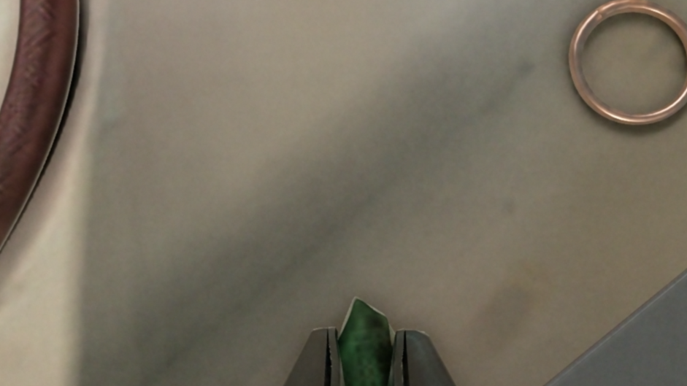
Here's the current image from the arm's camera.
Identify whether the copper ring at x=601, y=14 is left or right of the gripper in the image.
right
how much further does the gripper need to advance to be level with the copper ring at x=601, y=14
roughly 4.2 centimeters
